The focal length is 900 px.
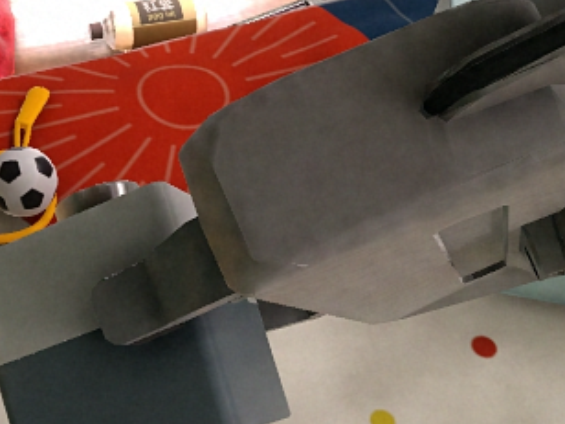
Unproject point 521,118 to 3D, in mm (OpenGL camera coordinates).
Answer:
(42, 16, -169)

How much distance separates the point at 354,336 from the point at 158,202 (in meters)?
0.206

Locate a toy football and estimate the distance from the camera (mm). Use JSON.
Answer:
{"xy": [21, 177], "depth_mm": 419}

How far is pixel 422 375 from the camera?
42.2 centimetres

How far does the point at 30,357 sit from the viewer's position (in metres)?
0.247

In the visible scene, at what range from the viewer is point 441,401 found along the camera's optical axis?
41.5 cm

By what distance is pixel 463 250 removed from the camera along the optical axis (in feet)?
0.840

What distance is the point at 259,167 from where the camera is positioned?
0.560ft

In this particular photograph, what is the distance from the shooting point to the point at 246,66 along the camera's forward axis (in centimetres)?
53.8

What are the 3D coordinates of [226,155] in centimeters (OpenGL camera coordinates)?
(-1.1, 1.1, -17.2)

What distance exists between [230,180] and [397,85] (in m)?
0.035

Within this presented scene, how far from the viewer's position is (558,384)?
43.3 centimetres

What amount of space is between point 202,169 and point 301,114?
0.071 feet

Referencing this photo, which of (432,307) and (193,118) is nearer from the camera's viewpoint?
(432,307)

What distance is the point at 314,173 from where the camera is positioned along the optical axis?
16.9 cm

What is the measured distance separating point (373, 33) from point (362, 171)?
422 millimetres
